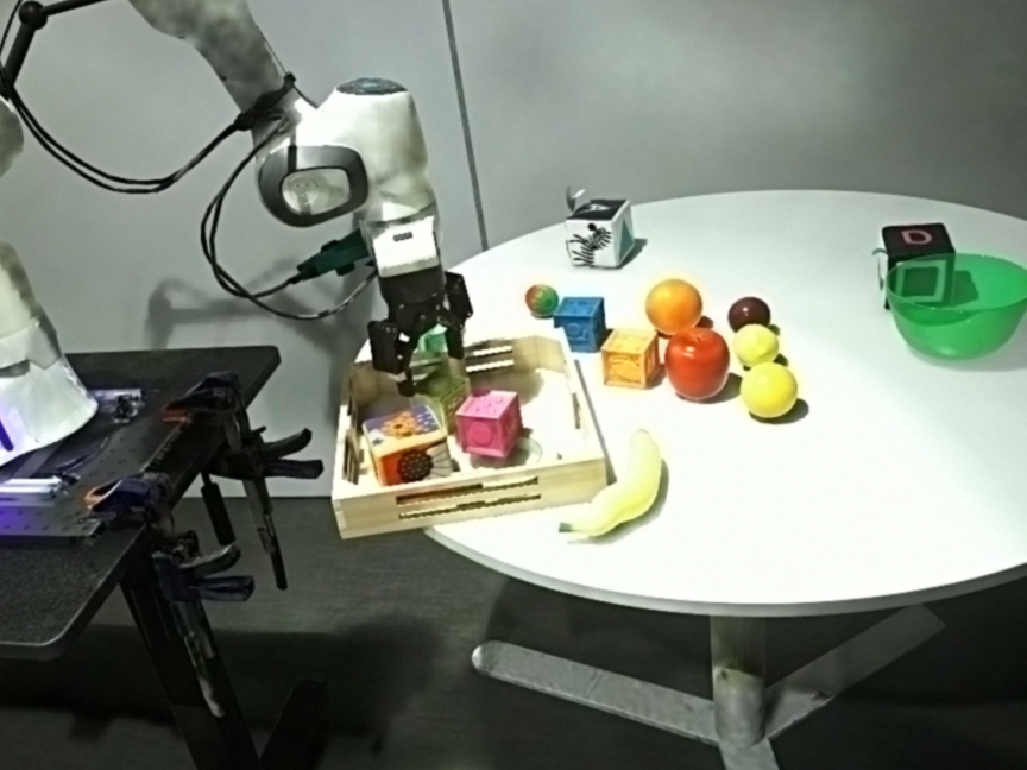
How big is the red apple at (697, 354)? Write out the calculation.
Actual size ~ 8.2 cm
Edges: (697, 327), (697, 398)
Size in pixels = 398 - 327 = 71 px
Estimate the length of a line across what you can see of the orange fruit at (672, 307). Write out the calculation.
Actual size ~ 7.0 cm
Edges: (653, 326), (694, 286)
Size in pixels = sqrt((694 - 653)**2 + (326 - 286)**2) = 57 px
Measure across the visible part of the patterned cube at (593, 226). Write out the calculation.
Actual size ~ 10.5 cm
Edges: (564, 225), (632, 228)
Size in pixels = sqrt((632 - 564)**2 + (228 - 225)**2) = 68 px
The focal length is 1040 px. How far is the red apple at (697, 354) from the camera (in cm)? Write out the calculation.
Distance from the camera = focal length * actual size / size in pixels = 1040 * 8.2 / 71 = 120.1 cm
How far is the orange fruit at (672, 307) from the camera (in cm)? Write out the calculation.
Distance from the camera = focal length * actual size / size in pixels = 1040 * 7.0 / 57 = 127.7 cm
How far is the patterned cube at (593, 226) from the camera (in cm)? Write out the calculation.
Distance from the camera = focal length * actual size / size in pixels = 1040 * 10.5 / 68 = 160.6 cm
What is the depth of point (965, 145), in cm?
171.0
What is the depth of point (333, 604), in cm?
213.5
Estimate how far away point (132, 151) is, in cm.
209.5
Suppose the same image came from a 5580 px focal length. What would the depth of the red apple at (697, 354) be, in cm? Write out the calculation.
Distance from the camera = focal length * actual size / size in pixels = 5580 * 8.2 / 71 = 644.5 cm
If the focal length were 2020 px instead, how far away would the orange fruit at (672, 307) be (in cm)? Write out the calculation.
Distance from the camera = focal length * actual size / size in pixels = 2020 * 7.0 / 57 = 248.1 cm
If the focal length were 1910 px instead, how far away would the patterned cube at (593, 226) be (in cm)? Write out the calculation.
Distance from the camera = focal length * actual size / size in pixels = 1910 * 10.5 / 68 = 294.9 cm
